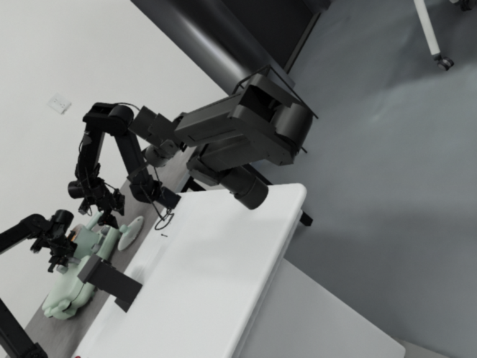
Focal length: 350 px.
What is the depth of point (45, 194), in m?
1.75
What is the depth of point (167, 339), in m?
0.72
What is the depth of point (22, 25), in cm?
174.5
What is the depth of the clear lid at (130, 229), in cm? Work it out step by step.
True span ≈ 15.1 cm
Endpoints: (117, 248), (141, 215)
Apparent span = sqrt((141 - 117)^2 + (248 - 215)^2) = 41 px
Distance = focal length * true span / apparent span = 350 * 15.1 / 41 = 128.9 cm
